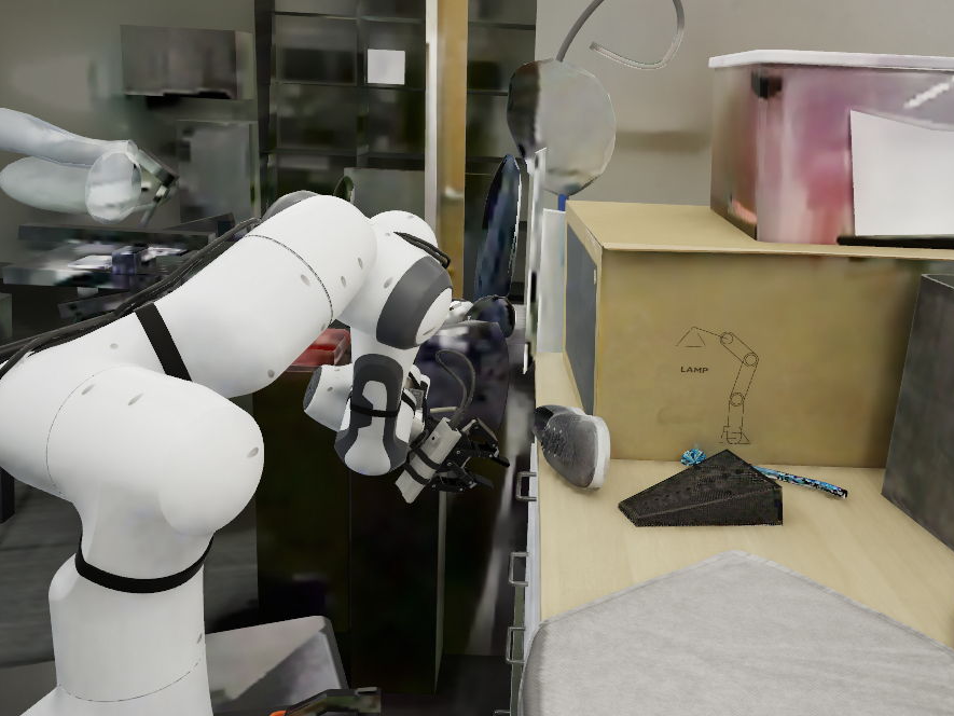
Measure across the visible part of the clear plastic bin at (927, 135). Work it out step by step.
Real size: about 26.0 cm
Edges: (886, 246), (894, 68)
Size in the image = sqrt((894 - 886)^2 + (246 - 68)^2) = 178 px
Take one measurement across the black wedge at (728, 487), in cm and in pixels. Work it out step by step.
Real size: about 17.7 cm
Edges: (646, 488), (781, 487)
Size in the image = sqrt((781 - 646)^2 + (488 - 487)^2) = 135 px
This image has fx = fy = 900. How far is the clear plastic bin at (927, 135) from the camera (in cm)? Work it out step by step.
Depth = focal length * real size / size in the image = 900 * 26.0 / 178 = 131.5 cm
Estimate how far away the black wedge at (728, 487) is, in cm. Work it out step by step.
Depth = focal length * real size / size in the image = 900 * 17.7 / 135 = 118.0 cm
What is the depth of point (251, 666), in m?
1.036
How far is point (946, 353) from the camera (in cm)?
116.6
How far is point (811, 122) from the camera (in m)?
1.305
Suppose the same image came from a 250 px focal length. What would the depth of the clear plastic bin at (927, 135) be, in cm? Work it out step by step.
Depth = focal length * real size / size in the image = 250 * 26.0 / 178 = 36.5 cm
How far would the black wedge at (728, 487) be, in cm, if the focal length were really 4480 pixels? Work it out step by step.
Depth = focal length * real size / size in the image = 4480 * 17.7 / 135 = 587.4 cm
